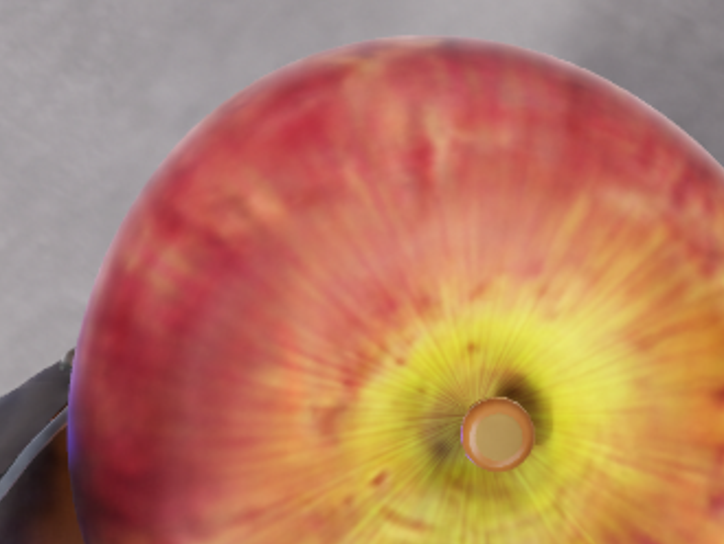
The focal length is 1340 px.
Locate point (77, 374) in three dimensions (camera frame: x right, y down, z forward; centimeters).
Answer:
(-2.3, 0.8, 11.2)

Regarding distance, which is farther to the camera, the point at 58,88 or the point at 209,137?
the point at 58,88

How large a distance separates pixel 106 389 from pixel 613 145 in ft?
0.14

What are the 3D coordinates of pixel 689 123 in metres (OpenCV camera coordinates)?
(0.060, -0.027, 0.241)

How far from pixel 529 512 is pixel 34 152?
16.0 cm

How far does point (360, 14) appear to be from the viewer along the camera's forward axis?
242mm

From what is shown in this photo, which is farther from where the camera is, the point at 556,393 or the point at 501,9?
the point at 501,9

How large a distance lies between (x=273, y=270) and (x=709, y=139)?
0.16 metres

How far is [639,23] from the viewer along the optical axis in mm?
240

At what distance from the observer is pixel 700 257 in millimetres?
105

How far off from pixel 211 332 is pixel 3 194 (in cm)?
15.5

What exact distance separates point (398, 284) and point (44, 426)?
3.3cm

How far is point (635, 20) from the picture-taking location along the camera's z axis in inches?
9.46

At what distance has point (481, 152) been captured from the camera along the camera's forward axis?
103mm

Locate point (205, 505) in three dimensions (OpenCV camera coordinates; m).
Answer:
(-0.012, 0.018, 0.103)

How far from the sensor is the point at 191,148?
0.365 ft

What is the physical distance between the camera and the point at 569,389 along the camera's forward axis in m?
0.11

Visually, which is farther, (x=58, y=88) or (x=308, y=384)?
(x=58, y=88)

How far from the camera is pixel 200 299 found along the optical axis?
103mm

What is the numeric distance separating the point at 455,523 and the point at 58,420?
3.5 centimetres

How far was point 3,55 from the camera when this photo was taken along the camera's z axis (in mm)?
245
